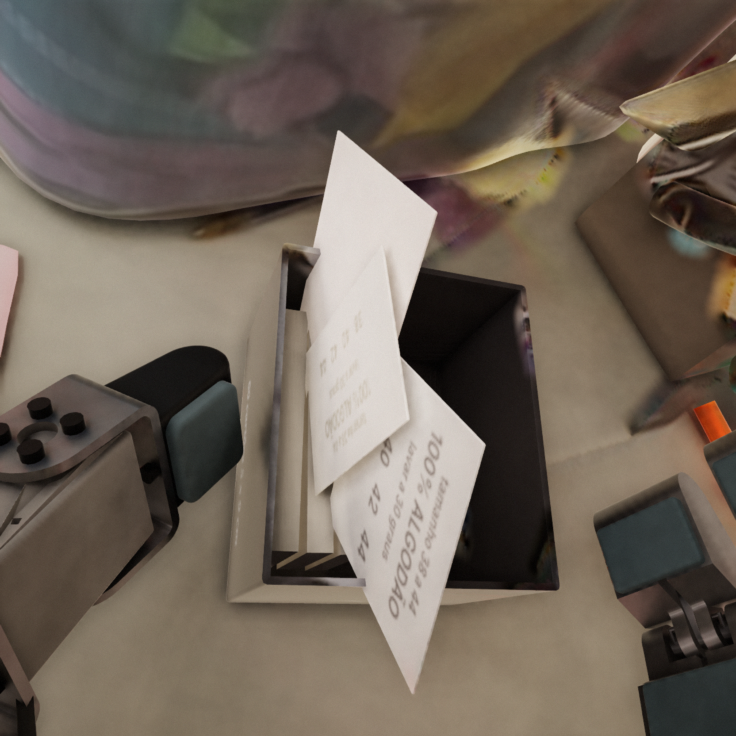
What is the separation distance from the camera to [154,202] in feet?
0.594

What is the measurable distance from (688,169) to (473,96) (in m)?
0.078

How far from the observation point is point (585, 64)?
0.208 metres

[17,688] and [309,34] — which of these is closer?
[17,688]

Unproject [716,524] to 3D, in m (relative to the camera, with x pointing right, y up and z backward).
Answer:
(0.084, -0.038, -0.155)

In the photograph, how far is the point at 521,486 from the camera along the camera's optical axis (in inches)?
6.11

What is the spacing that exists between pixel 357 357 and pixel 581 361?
135mm

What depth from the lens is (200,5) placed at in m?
0.125

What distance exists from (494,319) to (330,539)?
0.077 m

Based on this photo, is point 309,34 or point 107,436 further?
point 309,34

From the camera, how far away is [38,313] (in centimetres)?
17.8

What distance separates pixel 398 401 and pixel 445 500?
0.018m

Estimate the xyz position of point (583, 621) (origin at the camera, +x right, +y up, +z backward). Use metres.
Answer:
(0.065, -0.077, -0.195)

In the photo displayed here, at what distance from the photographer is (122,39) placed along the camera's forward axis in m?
0.130

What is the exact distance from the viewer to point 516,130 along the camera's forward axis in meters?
0.221

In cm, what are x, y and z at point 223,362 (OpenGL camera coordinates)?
(-3.1, 0.1, -13.6)

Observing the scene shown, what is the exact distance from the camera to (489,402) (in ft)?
0.576

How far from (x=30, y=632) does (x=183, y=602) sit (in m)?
0.064

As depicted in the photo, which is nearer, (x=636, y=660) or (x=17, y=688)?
(x=17, y=688)

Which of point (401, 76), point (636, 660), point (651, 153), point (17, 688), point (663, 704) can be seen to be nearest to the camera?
point (17, 688)

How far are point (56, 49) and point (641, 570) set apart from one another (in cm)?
17.2

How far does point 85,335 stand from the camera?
180mm

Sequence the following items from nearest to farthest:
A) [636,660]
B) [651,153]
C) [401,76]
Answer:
1. [401,76]
2. [636,660]
3. [651,153]
